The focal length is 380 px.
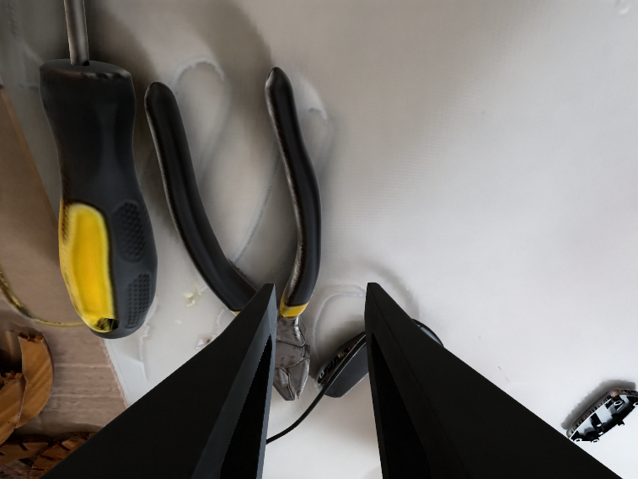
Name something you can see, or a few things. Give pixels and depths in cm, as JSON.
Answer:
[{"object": "black handled pliers", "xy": [281, 88], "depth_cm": 10.3}, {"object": "black cord", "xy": [346, 357], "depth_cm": 16.9}]

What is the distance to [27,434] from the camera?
222 mm

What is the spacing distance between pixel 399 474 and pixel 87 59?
130 millimetres

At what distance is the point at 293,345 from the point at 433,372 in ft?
0.36

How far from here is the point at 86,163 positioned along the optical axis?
0.351ft

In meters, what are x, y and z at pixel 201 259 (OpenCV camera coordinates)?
(-0.042, 0.007, 0.136)

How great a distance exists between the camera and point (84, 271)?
12.0 cm

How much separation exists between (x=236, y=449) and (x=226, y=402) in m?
0.04

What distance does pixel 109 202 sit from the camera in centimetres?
11.4

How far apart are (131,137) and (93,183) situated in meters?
0.02

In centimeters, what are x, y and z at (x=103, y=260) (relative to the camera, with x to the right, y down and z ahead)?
(-6.8, 0.7, 12.0)

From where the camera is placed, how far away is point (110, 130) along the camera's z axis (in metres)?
0.10

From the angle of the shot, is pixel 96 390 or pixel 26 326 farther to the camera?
pixel 96 390

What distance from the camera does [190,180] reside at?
122mm

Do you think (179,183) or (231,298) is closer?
(179,183)

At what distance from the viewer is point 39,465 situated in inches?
8.85

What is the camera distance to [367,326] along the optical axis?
0.370 feet

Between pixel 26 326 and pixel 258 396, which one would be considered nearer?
pixel 258 396
